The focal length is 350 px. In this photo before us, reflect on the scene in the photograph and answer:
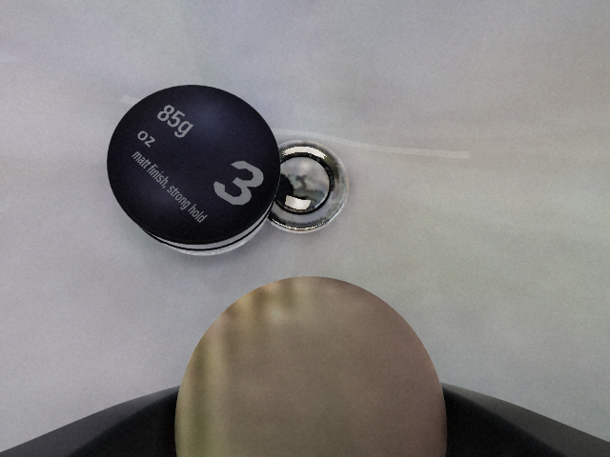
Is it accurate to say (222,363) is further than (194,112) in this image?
No

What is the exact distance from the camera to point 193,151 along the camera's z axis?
147mm

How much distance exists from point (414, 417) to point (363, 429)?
0.014 m

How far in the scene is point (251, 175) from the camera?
15.1 cm

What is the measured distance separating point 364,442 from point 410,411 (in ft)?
0.047

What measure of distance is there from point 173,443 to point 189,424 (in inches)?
0.44

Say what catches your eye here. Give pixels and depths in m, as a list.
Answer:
- sink drain stopper [309, 182]: 0.196 m

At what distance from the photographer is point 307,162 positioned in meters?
0.200

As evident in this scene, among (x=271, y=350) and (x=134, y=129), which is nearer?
(x=271, y=350)

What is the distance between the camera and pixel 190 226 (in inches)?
5.60

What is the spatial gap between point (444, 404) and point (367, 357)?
2.3 centimetres

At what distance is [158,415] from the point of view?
0.087 m

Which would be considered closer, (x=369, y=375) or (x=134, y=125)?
(x=369, y=375)

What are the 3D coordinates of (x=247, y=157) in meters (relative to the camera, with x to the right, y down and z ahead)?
(-0.025, -0.031, 0.151)

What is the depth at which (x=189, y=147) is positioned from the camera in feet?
0.483

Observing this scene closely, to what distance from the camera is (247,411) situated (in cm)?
9.1

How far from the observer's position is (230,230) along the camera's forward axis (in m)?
0.145

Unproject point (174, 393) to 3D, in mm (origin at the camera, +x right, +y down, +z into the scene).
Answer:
(-37, 47, 99)
